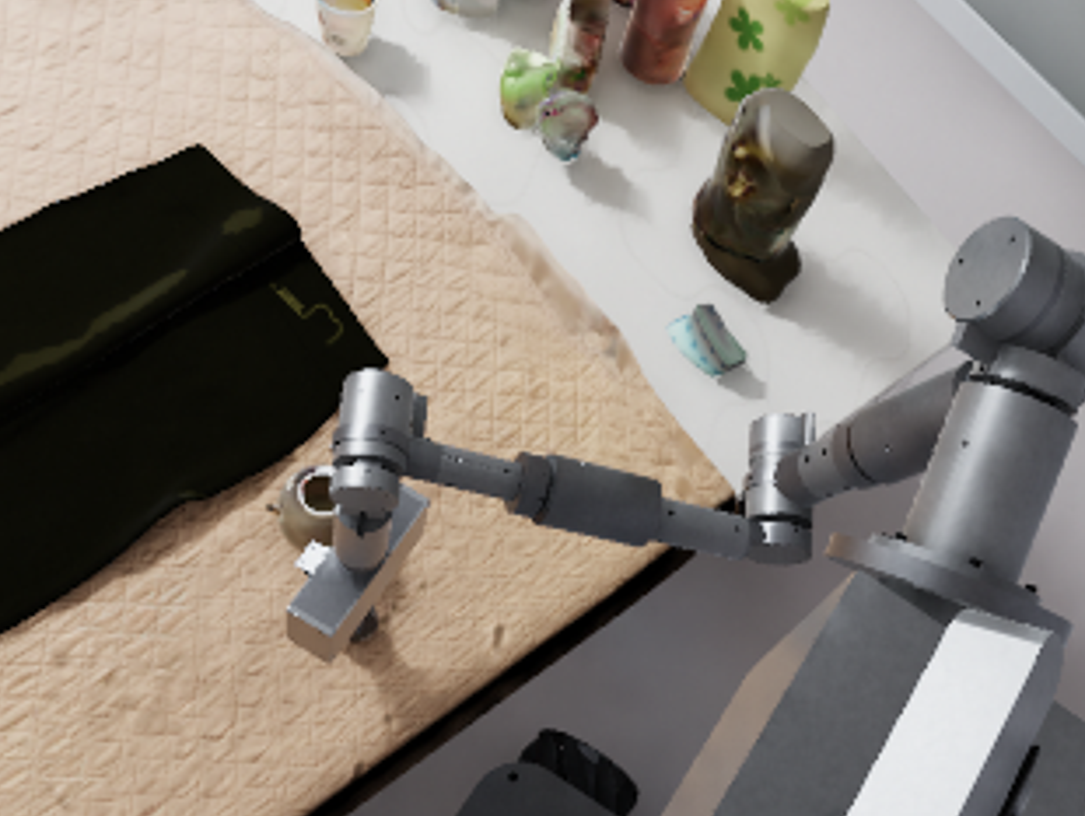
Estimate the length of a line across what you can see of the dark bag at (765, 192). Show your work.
Actual span ~ 11.3 cm
Endpoints: (714, 167), (806, 213)
Span in pixels = sqrt((806 - 714)**2 + (213 - 167)**2) = 103 px
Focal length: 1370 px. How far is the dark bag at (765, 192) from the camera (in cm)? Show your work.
Depth = focal length * actual span / span in pixels = 1370 * 11.3 / 103 = 150.3 cm
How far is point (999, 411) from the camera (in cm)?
86.5
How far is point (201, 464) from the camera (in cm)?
133.7
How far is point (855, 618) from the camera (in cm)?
76.5
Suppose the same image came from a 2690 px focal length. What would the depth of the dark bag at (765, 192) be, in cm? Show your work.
Depth = focal length * actual span / span in pixels = 2690 * 11.3 / 103 = 295.1 cm
